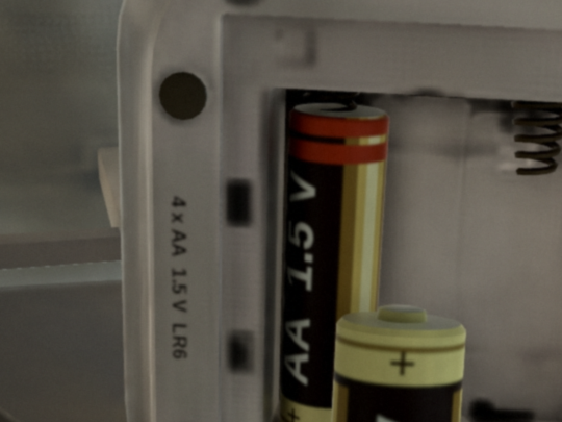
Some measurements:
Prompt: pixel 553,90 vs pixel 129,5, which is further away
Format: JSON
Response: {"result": "pixel 129,5"}

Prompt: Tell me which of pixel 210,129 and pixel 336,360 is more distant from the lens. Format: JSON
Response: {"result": "pixel 210,129"}

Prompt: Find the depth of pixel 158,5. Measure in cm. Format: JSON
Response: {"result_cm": 13.5}

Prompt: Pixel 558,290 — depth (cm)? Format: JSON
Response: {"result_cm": 15.1}

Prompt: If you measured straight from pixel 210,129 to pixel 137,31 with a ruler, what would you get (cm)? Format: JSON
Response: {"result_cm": 2.1}

